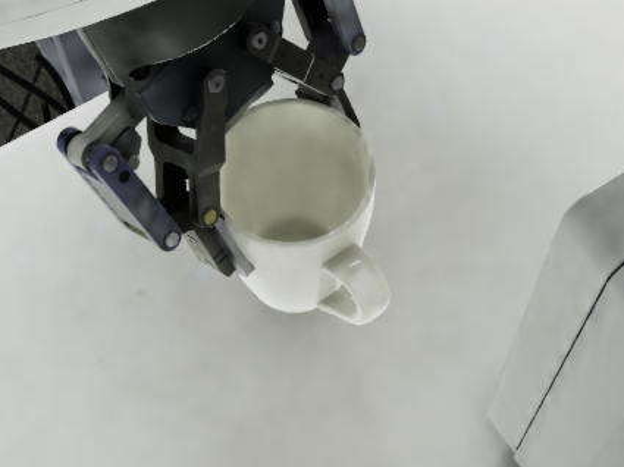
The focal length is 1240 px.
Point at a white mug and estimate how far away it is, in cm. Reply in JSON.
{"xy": [276, 163], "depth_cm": 57.0}
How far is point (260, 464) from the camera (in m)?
0.60
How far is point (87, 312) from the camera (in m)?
0.63
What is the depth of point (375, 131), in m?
0.68
